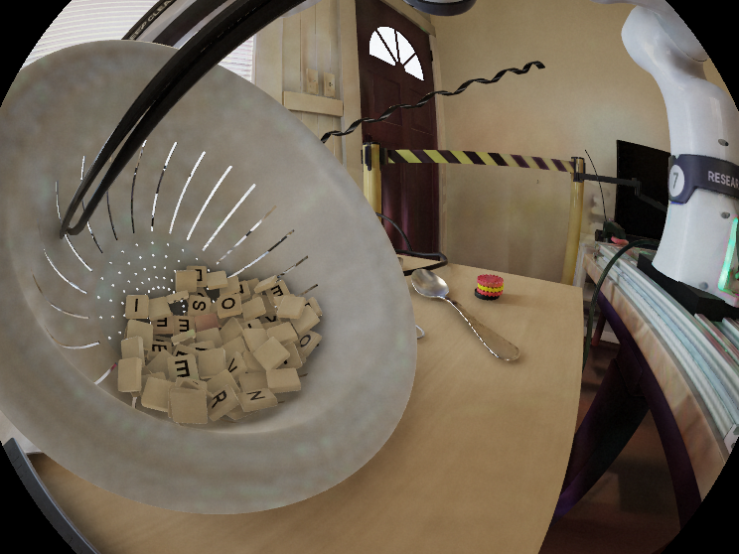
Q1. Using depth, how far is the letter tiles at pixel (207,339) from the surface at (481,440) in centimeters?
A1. Looks like 19.4cm.

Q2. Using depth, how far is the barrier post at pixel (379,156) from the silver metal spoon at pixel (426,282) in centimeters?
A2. Looks like 72.3cm.

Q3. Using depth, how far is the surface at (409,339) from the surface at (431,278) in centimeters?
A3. Looks like 20.2cm.

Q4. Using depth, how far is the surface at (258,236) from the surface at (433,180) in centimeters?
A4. Looks like 181.6cm.

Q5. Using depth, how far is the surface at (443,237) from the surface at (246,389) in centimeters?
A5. Looks like 204.4cm.

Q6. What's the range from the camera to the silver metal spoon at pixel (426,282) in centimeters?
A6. The depth is 34.9cm.

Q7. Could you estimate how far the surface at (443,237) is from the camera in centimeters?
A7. About 204.9cm.

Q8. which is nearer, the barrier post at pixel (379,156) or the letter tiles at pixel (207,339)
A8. The nearer one is the letter tiles.

